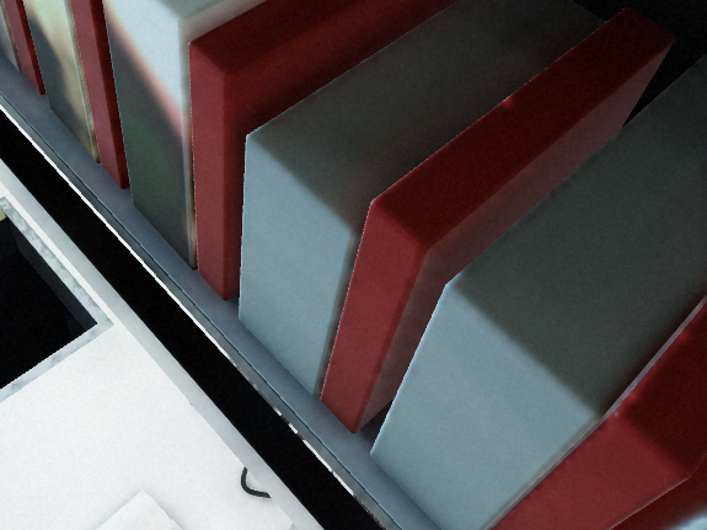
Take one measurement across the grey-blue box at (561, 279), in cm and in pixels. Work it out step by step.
Real span ≈ 5.6 cm
Edges: (510, 226), (645, 366)
Span in the image = √((645 − 510)² + (366 − 226)²) = 194 px
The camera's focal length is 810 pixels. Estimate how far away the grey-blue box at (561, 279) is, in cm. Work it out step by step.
Distance = focal length × real span ÷ span in the image = 810 × 5.6 ÷ 194 = 23.4 cm
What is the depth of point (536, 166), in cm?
27.8
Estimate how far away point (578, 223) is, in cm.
25.9
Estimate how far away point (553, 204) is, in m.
0.26
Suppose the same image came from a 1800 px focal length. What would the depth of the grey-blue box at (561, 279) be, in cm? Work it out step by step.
Distance = focal length × real span ÷ span in the image = 1800 × 5.6 ÷ 194 = 52.0 cm
